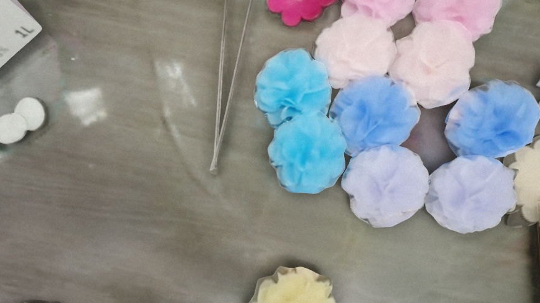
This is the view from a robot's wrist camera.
The breadth of the blue fabric flower at x=320, y=155 is about 47 millimeters.
The distance of the blue fabric flower at x=320, y=155 from the lilac fabric flower at x=489, y=188 is about 98 millimeters.
